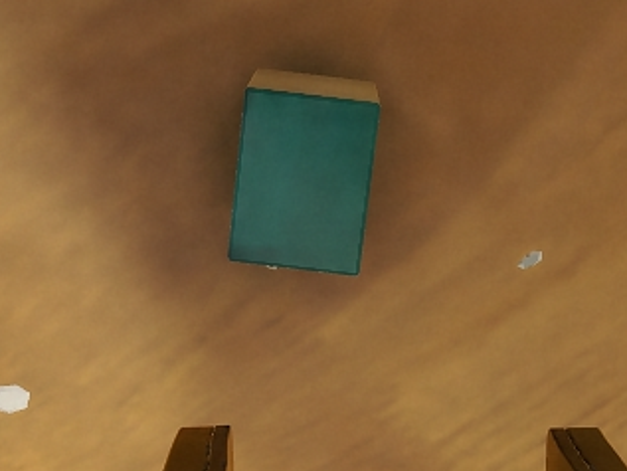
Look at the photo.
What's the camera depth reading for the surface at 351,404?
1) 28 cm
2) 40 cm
1
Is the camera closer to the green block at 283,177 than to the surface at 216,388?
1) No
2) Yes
2
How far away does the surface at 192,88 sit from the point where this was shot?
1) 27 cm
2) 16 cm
1
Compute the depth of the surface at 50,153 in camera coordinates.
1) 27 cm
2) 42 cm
1
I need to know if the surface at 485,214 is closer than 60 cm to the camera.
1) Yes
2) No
1
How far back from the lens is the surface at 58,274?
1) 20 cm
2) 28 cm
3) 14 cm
2
